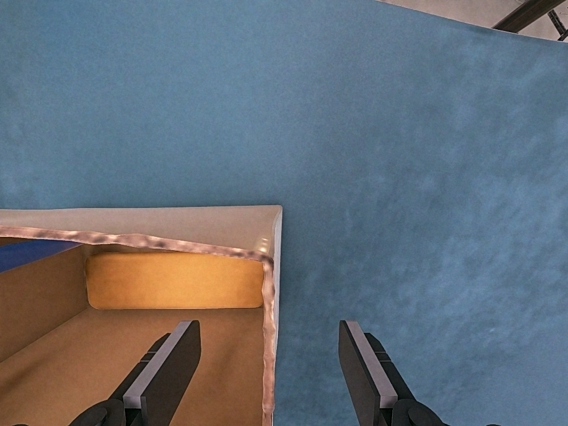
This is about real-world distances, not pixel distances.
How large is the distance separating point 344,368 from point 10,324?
0.272 meters

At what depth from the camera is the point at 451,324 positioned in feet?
0.820

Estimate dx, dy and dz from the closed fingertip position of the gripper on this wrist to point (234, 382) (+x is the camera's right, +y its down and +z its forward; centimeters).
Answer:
(-3.0, 6.5, 5.4)

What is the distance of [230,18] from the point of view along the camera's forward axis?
0.674 feet

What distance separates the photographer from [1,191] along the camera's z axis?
0.230m

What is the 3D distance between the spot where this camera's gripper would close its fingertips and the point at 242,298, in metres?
0.141

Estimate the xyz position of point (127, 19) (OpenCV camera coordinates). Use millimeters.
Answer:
(-155, -192, 206)

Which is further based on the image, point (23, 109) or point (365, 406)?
point (23, 109)

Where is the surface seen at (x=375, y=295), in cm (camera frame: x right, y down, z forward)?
(10.8, 9.8, 24.5)

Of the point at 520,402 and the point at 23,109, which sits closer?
the point at 23,109

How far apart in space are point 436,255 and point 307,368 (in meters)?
0.207

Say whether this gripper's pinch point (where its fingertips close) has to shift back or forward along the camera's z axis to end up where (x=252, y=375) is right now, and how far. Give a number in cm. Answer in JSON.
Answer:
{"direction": "forward", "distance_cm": 5.9}

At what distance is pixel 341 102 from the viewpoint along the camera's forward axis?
0.708 feet

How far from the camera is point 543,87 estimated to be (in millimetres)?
213

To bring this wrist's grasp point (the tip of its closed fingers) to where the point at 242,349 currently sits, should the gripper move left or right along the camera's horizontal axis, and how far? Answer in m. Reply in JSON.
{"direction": "left", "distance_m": 0.029}

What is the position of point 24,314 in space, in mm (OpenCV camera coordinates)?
(-231, 90, 184)

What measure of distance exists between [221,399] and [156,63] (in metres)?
0.300

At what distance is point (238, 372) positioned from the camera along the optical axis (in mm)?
160

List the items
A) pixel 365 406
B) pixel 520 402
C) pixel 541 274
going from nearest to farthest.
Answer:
pixel 365 406, pixel 541 274, pixel 520 402

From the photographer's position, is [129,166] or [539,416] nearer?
[129,166]

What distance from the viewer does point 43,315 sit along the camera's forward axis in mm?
199

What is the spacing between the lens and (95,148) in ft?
0.733

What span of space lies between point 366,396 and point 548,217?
0.320 m

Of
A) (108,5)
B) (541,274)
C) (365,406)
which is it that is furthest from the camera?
(541,274)

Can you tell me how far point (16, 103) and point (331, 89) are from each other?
0.329m

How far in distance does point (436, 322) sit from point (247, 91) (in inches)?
13.42

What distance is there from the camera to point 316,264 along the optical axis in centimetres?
24.0
